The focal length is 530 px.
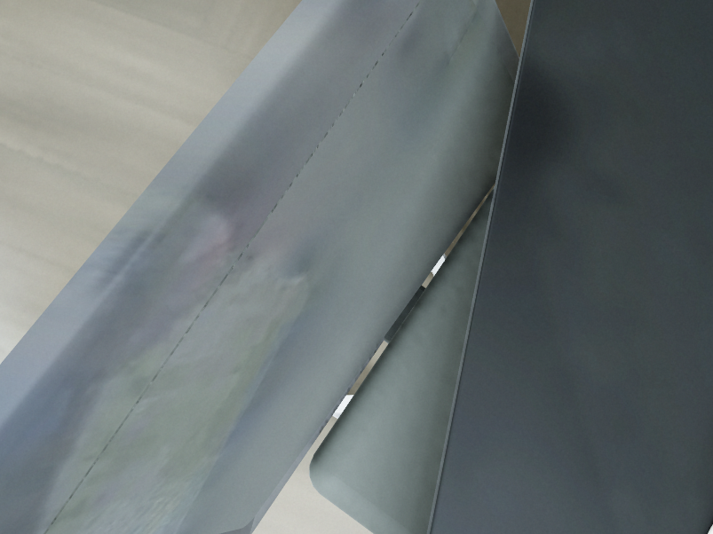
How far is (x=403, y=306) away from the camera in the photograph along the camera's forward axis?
60.8 cm

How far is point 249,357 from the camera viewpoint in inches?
15.12

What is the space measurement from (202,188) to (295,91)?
0.072 m

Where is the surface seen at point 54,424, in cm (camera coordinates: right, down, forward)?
(-14.7, 7.7, 26.6)

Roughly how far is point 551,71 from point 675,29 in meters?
0.088

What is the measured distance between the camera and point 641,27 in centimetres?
33.6

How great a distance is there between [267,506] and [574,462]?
16.07 inches

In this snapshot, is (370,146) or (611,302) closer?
(611,302)

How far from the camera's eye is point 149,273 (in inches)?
10.51

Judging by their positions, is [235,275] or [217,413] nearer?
[235,275]

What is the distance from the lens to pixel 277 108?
0.279m

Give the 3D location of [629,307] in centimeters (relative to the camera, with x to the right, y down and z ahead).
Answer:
(15.8, 2.3, 30.5)

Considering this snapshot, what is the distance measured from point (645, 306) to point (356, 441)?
34.2 centimetres

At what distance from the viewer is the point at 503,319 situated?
0.304m

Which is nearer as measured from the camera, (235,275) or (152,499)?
(235,275)

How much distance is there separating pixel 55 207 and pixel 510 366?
1060mm

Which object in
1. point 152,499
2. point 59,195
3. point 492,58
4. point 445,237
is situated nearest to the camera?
point 152,499

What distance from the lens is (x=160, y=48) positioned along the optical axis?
1.142 meters

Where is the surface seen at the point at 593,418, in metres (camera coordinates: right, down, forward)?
(0.132, 0.084, 0.294)

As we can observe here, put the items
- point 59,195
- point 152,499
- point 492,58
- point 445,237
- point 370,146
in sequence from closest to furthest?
1. point 370,146
2. point 152,499
3. point 492,58
4. point 445,237
5. point 59,195

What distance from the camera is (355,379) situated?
0.622 metres

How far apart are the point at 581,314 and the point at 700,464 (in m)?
0.101

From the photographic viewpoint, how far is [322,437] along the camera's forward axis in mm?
1003
